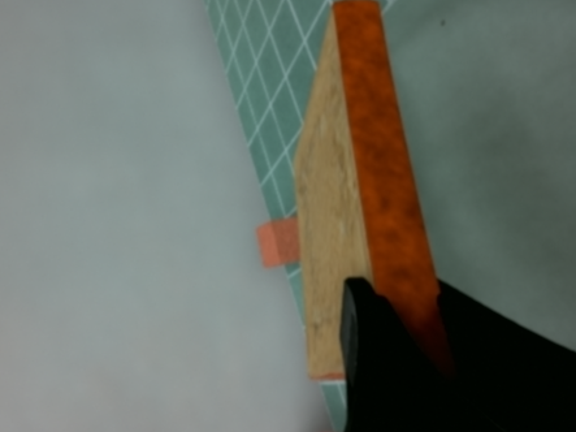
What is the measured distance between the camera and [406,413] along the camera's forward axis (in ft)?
0.196

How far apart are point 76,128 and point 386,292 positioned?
1.243 ft

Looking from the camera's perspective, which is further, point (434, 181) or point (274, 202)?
point (274, 202)

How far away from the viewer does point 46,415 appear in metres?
0.298

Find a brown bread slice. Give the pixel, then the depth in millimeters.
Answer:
[379, 240], 107 millimeters

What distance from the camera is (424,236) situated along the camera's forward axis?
0.109 meters

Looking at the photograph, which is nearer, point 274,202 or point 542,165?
point 542,165

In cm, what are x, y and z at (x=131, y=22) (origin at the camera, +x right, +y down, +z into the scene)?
(-17.7, -21.9, 45.6)

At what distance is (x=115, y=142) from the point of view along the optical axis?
15.59 inches

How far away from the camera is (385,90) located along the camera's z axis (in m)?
0.126

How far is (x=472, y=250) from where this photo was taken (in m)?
0.205

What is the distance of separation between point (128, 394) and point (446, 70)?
0.310m

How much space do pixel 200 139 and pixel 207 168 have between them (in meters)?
0.034

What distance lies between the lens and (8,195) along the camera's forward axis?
342mm

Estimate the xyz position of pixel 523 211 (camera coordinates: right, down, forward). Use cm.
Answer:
(9.1, -0.2, 18.0)

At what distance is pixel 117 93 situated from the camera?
0.417 meters

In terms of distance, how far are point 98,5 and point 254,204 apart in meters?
0.288

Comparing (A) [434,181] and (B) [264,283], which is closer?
(A) [434,181]
